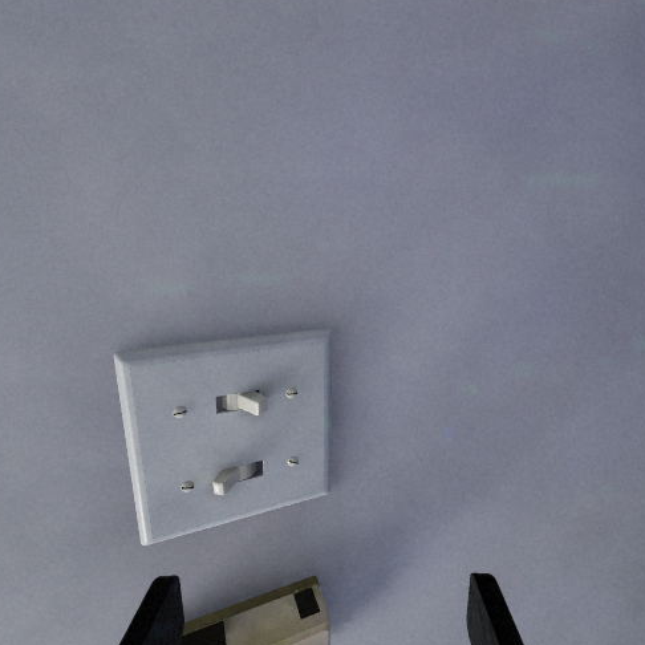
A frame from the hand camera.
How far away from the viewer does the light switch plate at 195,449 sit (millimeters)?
217 mm.
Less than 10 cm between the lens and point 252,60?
Nope.
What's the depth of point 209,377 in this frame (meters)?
0.209 m.
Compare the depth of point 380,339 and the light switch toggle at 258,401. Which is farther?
Point 380,339.
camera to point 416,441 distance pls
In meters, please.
0.280 m.
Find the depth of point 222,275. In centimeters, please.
20.2 cm.
